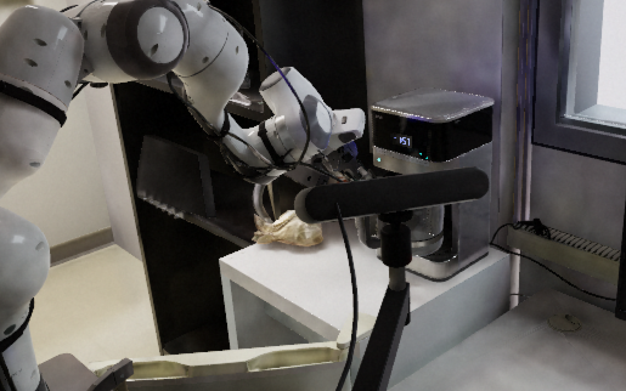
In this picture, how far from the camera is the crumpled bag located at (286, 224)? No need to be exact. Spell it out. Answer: One hundred sixty-six centimetres
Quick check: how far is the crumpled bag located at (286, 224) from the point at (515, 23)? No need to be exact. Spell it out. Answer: Sixty-nine centimetres
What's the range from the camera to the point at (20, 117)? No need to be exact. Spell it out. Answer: Seventy-eight centimetres
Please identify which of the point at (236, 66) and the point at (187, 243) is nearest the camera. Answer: The point at (236, 66)
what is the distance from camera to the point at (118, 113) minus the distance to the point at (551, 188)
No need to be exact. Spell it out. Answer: Seventy-four centimetres
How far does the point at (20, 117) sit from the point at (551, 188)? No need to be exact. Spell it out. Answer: One hundred twenty centimetres
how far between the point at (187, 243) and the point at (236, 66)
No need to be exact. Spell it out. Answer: One hundred seventy-three centimetres
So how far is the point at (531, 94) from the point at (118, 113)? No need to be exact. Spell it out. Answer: One hundred thirty-nine centimetres
